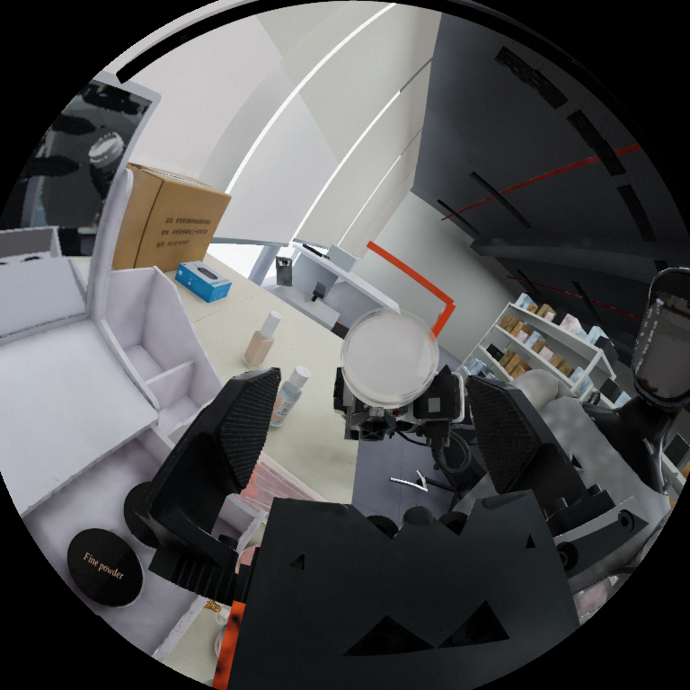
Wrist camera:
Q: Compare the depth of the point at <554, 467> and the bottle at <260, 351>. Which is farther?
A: The bottle at <260, 351>.
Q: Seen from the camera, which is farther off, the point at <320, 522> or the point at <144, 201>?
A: The point at <144, 201>.
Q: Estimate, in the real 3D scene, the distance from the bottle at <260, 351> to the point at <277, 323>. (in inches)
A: 2.3 in.
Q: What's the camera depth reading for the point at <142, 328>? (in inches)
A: 11.2 in.
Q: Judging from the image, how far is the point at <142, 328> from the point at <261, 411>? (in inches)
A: 13.1 in.
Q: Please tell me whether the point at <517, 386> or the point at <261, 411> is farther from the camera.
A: The point at <517, 386>.
